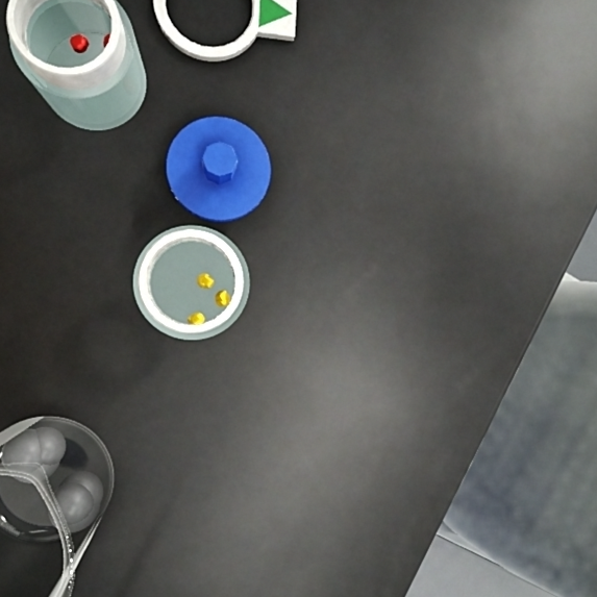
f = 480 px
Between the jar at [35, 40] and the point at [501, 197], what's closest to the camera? The jar at [35, 40].
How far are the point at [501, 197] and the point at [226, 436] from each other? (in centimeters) About 22.4 cm.
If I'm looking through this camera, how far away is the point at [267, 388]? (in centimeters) Depth: 28.0 cm.
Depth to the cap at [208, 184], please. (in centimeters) 25.1 cm or so.
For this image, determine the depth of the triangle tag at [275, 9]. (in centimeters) That's 27.9 cm.
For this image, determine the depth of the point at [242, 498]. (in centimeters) Around 27.7 cm.
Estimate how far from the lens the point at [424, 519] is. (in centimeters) Close to 29.6 cm.
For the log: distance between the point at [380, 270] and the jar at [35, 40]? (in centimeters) Roughly 21.9 cm.
